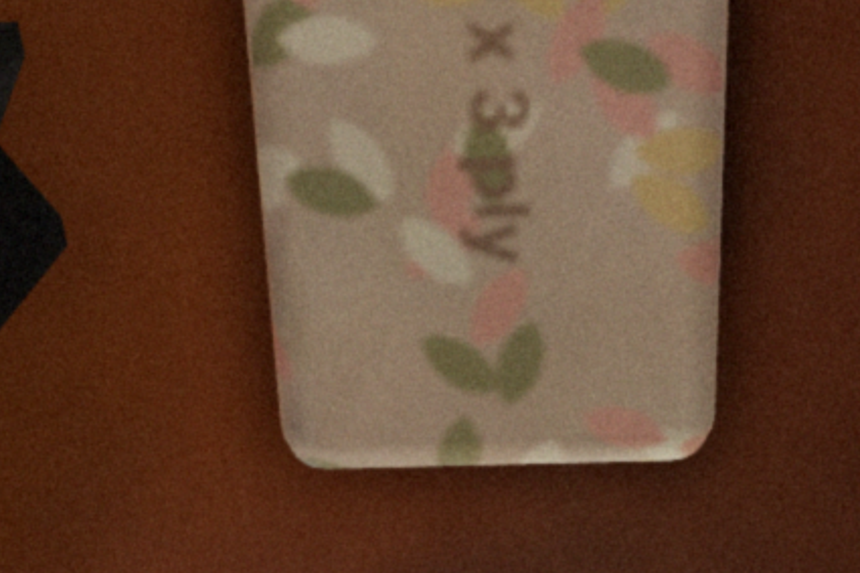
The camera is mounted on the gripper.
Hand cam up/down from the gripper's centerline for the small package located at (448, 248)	Down
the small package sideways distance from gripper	Left by 0.4 cm
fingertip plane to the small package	1.7 cm
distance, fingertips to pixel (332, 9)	2.8 cm
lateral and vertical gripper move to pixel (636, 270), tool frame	Right by 2.0 cm, down by 3.1 cm
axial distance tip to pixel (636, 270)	1.6 cm
